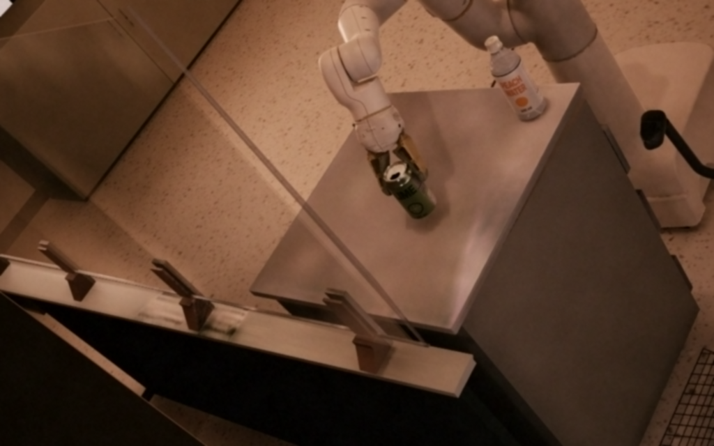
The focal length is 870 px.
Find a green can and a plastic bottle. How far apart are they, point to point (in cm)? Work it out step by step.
Green can: pixel (416, 208), depth ≈ 174.1 cm
Plastic bottle: pixel (521, 90), depth ≈ 176.8 cm
Offset in the image plane ≈ 32.0 cm
Depth offset = 176.8 - 174.1 = 2.7 cm
Straight-line distance = √(offset in the image plane² + depth offset²) = √(32.0² + 2.7²) = 32.1 cm
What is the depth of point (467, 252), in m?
1.674
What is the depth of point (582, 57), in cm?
221.6
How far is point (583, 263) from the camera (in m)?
1.859
